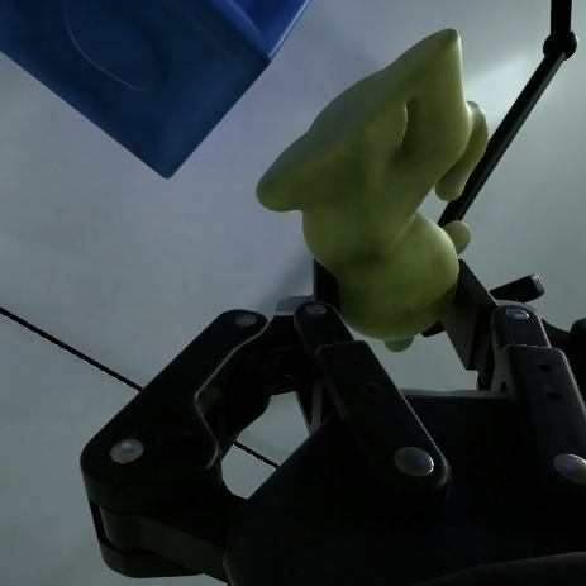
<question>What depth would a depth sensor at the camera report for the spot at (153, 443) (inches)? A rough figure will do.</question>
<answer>3in</answer>
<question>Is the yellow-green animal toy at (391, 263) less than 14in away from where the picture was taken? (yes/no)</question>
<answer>Yes</answer>
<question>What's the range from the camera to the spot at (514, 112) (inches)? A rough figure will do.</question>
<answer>27in</answer>
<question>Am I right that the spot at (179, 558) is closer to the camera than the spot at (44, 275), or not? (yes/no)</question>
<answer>Yes</answer>
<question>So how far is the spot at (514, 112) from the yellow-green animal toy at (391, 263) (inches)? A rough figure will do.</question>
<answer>26in</answer>
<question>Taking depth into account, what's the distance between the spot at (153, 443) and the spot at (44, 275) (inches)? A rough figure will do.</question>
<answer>22in</answer>
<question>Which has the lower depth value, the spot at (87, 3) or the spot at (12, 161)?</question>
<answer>The spot at (87, 3)</answer>
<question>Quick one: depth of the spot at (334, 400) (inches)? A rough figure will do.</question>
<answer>4in</answer>
